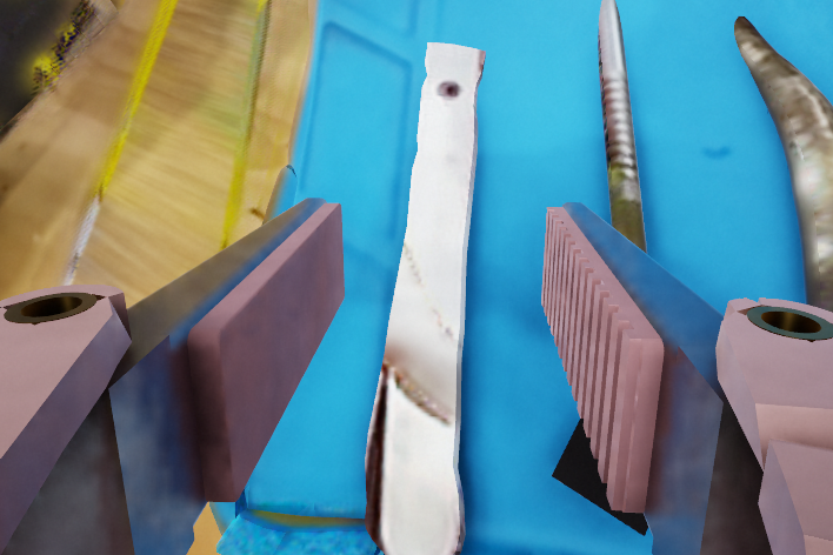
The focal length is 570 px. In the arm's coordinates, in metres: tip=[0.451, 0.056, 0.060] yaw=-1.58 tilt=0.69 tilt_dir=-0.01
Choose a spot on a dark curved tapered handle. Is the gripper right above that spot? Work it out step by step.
Dark curved tapered handle: at (828, 260)
Spot straight below the gripper: (444, 287)
Offset right in the image ≈ 0.082 m
Offset up in the image ≈ 0.005 m
Image right, in the arm's axes = (cos(yaw), sin(yaw)) = (cos(-1.58), sin(-1.58)) = (-0.009, -1.000)
Image up, in the arm's axes = (-sin(yaw), cos(yaw)) = (1.000, -0.009)
Move = offset right × image right + offset up × image up = 0.082 × (-0.009, -1.000) + 0.005 × (1.000, -0.009) = (0.004, -0.082) m
Target = tip + move = (0.451, 0.056) + (0.004, -0.082) = (0.455, -0.026) m
Length of the move = √(0.004² + (-0.082)²) = 0.082 m
Lined up (within 0.02 m)? 0.082 ≥ 0.02, so no
